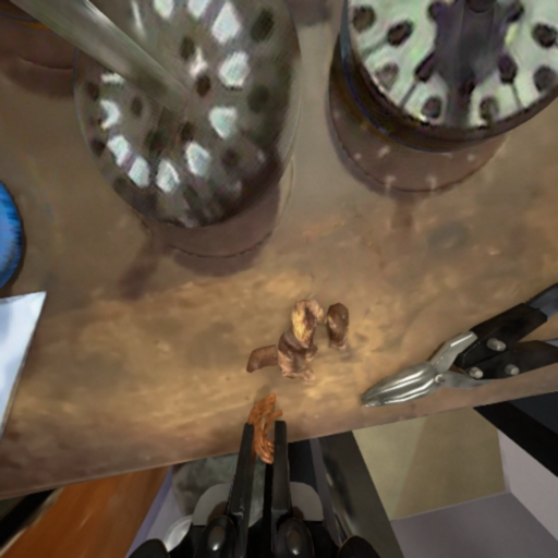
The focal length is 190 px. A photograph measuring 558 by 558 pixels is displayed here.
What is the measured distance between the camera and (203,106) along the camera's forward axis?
0.351 feet

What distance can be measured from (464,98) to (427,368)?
0.654 feet

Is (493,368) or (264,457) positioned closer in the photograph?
(264,457)

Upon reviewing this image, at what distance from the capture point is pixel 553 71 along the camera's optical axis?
0.359 feet

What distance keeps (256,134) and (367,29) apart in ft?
0.29

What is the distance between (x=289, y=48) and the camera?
95mm

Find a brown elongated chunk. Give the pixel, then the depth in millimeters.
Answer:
[338,316], 162 millimeters

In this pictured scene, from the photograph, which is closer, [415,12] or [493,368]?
[415,12]

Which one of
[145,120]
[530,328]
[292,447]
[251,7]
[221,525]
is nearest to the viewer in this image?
[221,525]

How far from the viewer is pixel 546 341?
0.17m

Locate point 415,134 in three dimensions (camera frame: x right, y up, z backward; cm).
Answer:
(8.7, 9.2, -11.8)

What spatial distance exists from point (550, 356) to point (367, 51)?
0.905ft

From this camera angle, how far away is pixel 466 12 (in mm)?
106

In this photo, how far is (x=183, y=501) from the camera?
0.55 meters

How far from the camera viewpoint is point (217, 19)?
97 millimetres

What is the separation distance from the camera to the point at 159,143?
11.5cm

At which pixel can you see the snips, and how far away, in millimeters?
(487, 362), 161 millimeters

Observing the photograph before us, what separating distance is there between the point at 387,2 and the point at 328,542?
25.2cm

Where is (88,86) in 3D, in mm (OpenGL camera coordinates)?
(-118, 119, -115)
